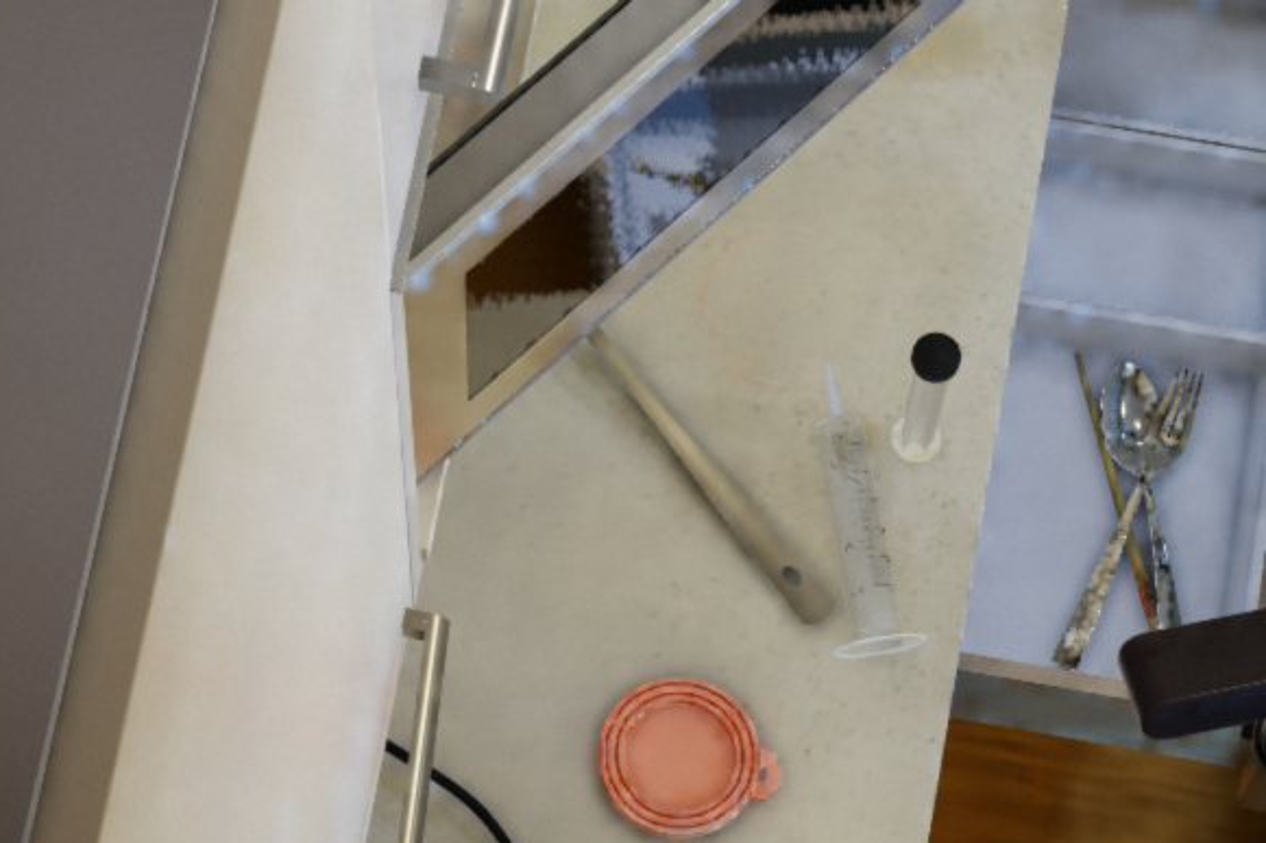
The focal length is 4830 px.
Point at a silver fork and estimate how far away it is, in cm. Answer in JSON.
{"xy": [1155, 445], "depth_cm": 299.9}
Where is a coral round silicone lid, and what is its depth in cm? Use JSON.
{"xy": [676, 746], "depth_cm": 277.5}
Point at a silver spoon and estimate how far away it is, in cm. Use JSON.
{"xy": [1131, 401], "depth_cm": 301.1}
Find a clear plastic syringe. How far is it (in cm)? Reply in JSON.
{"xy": [870, 615], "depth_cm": 277.4}
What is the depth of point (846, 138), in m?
2.90
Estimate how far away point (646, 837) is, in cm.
276.2
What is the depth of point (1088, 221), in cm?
305.5
